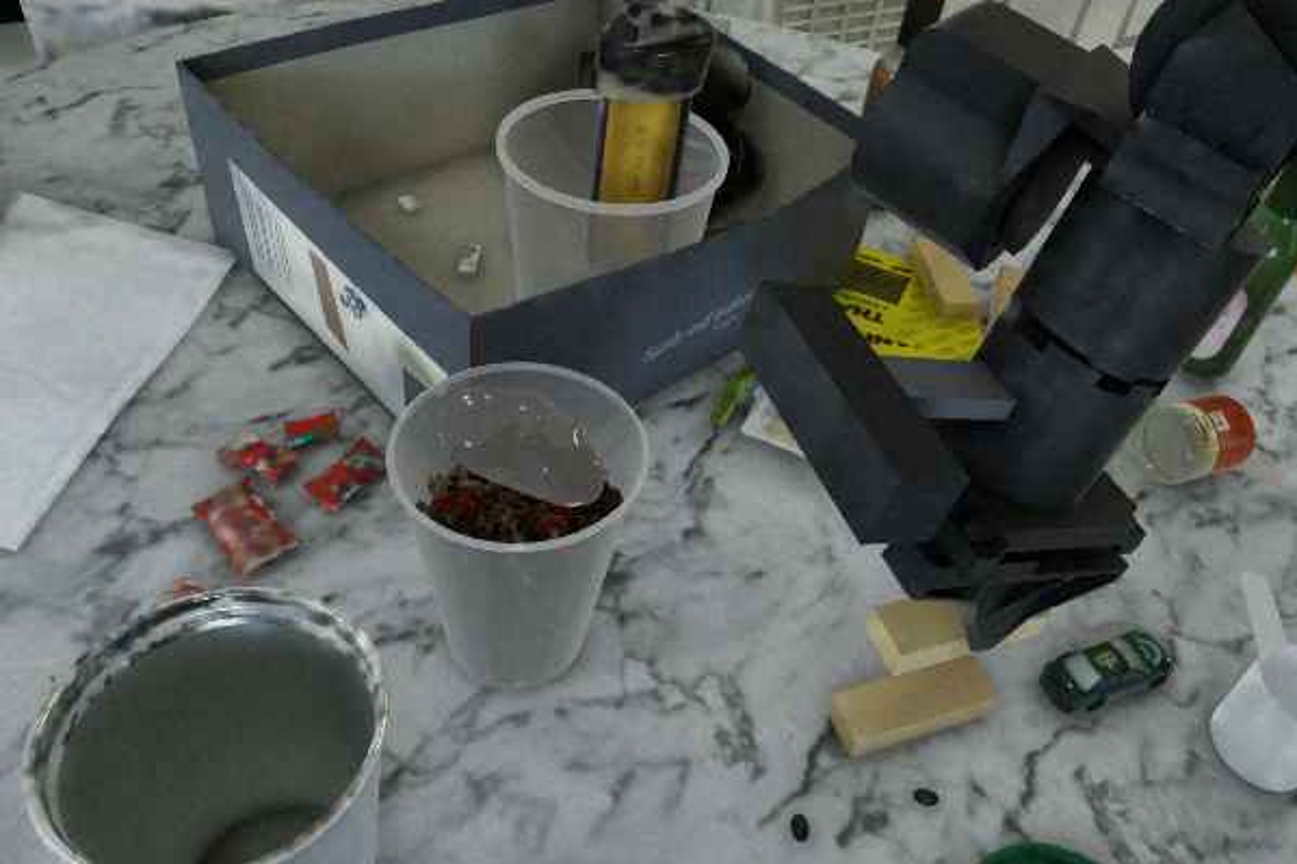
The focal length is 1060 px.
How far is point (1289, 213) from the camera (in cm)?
62.9
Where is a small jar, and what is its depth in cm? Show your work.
Position in the image: (1189, 438)
Edge pixels: (1179, 403), (1197, 476)
Size in the image = √((1197 - 1179)² + (476 - 403)²) = 75 px
Physical size ≈ 4.3 cm
Depth = focal length × physical size / size in the image = 1060 × 4.3 / 75 = 60.8 cm
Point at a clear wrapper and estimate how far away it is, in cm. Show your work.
Position in the image: (527, 453)
Edge pixels: (445, 409), (603, 472)
Size in the image = √((603 - 445)² + (472 - 409)²) = 170 px
Physical size ≈ 6.8 cm
Depth = focal length × physical size / size in the image = 1060 × 6.8 / 170 = 42.4 cm
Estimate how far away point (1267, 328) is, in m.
0.762
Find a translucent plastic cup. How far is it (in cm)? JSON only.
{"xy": [551, 598], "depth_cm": 40.8}
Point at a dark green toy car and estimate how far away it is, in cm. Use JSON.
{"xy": [1103, 661], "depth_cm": 49.9}
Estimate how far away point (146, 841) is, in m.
0.355
